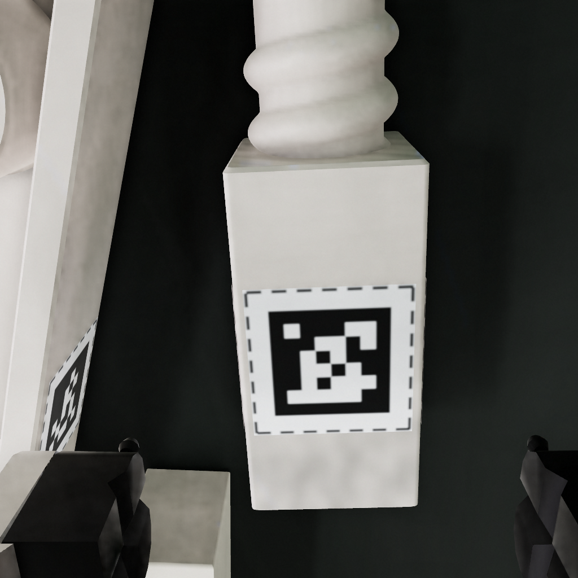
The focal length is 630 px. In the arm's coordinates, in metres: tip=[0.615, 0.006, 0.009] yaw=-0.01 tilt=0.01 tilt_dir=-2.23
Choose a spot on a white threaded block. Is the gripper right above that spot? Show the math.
White threaded block: at (318, 126)
Spot straight below the gripper: (325, 389)
Error right in the picture ≈ -0.001 m
Error up in the picture ≈ 0.042 m
Picture right, in the arm's axes = (cos(yaw), sin(yaw)) = (cos(-0.01), sin(-0.01)) = (1.000, -0.010)
Picture up, in the arm's axes = (-sin(yaw), cos(yaw)) = (0.010, 1.000)
Move = error right · picture right + error up · picture up = -0.001 · (1.000, -0.010) + 0.042 · (0.010, 1.000) = (-0.001, 0.042) m
Goal = tip + move = (0.615, 0.006) + (-0.001, 0.042) = (0.614, 0.048) m
Distance to move = √((-0.001)² + 0.042²) = 0.042 m
Lined up (within 0.02 m)? 0.042 ≥ 0.02, so no
